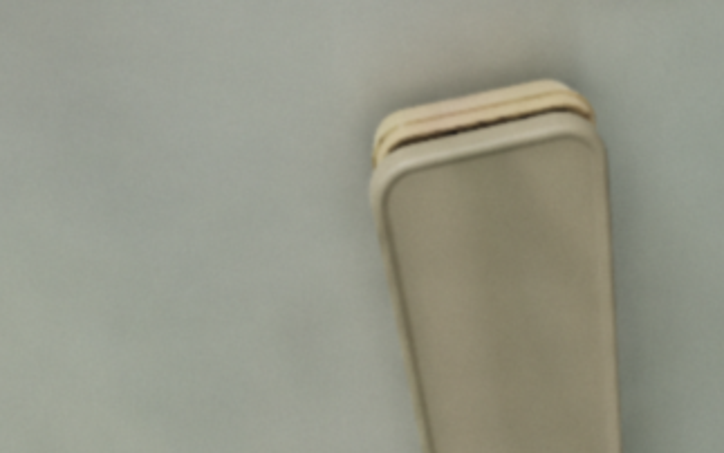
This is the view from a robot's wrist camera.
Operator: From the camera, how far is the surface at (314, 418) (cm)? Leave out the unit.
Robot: 30.8
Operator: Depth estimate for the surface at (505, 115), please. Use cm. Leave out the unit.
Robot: 23.6
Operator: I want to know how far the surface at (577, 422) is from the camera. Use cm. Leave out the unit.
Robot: 27.4
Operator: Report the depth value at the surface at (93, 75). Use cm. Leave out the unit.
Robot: 25.0
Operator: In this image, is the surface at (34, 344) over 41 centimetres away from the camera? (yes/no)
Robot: No.
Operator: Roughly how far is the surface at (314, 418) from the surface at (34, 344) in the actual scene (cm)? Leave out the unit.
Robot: 8.9
